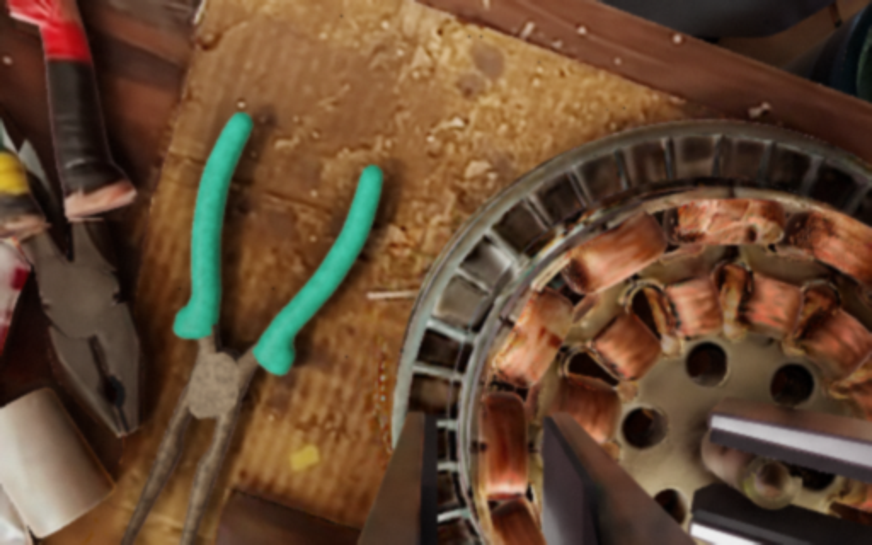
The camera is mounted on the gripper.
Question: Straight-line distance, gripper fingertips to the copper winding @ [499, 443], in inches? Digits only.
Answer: 0.5

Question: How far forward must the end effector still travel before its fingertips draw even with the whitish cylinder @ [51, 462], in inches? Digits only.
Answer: 2.4

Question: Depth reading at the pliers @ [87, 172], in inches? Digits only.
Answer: 9.7

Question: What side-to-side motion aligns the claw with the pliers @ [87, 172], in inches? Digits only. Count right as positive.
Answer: -5.1

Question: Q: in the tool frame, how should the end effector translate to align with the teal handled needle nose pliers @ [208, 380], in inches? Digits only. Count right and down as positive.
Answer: [-3.6, -0.3]

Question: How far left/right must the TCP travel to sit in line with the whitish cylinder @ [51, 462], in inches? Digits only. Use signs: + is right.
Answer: -5.4

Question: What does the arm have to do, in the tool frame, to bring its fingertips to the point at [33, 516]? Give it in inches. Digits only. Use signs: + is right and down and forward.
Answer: [-5.6, 1.3, 2.3]

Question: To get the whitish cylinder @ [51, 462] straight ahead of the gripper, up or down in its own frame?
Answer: down

